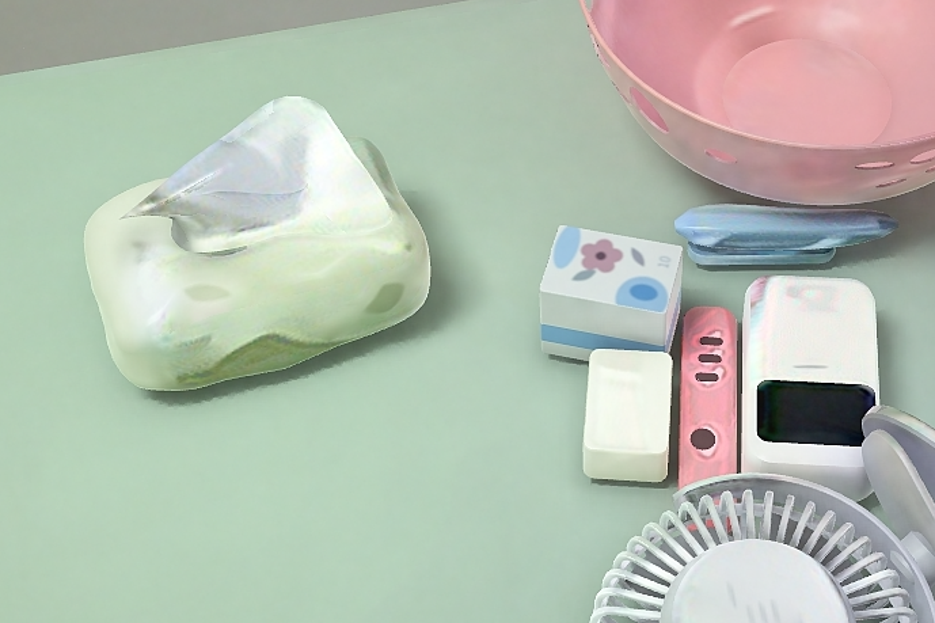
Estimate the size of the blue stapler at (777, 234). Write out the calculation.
Physical span: about 10.8 cm
Endpoints: (678, 234), (887, 234)
Span in the image = 887 - 678 = 209 px
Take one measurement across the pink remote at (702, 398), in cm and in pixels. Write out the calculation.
Physical span: about 2.8 cm
Endpoints: (680, 398), (736, 398)
Span in the image = 736 - 680 = 56 px
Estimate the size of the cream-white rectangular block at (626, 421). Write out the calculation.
Physical span: about 6.5 cm
Endpoints: (623, 480), (631, 350)
Span in the image = sqrt((631 - 623)^2 + (480 - 350)^2) = 130 px
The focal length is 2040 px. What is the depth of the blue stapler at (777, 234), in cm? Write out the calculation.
Depth = focal length * physical span / span in the image = 2040 * 10.8 / 209 = 105.4 cm
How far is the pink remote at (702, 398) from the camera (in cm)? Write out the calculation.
Depth = focal length * physical span / span in the image = 2040 * 2.8 / 56 = 102.0 cm
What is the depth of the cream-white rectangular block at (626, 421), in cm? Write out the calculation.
Depth = focal length * physical span / span in the image = 2040 * 6.5 / 130 = 102.0 cm
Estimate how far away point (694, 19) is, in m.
1.171
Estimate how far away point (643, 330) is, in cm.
101.0
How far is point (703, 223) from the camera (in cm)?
106.3
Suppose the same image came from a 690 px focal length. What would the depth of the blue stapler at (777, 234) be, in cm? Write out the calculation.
Depth = focal length * physical span / span in the image = 690 * 10.8 / 209 = 35.7 cm
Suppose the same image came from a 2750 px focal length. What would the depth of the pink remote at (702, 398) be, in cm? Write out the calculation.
Depth = focal length * physical span / span in the image = 2750 * 2.8 / 56 = 137.5 cm
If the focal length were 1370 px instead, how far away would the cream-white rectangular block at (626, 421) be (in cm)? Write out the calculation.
Depth = focal length * physical span / span in the image = 1370 * 6.5 / 130 = 68.5 cm
